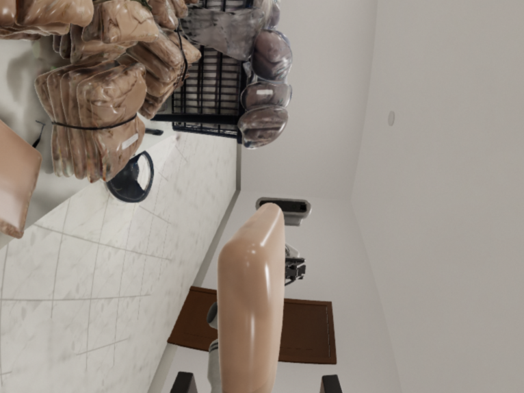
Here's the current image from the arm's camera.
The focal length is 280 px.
Q: Tell me the sideways offset of point (128, 140) relative to the end effector.
A: From here, 0.226m to the left.
Q: left/right + up/down from the gripper's centerline to point (69, 107)
A: Adjust 0.298m to the left and 0.181m up.
Q: Is point (24, 144) sitting left or right of the fingertips?
A: It's left for point (24, 144).
Q: Along the gripper's forward direction, how far do the fingertips have left to point (128, 140)?
A: Point (128, 140): 0.328m.
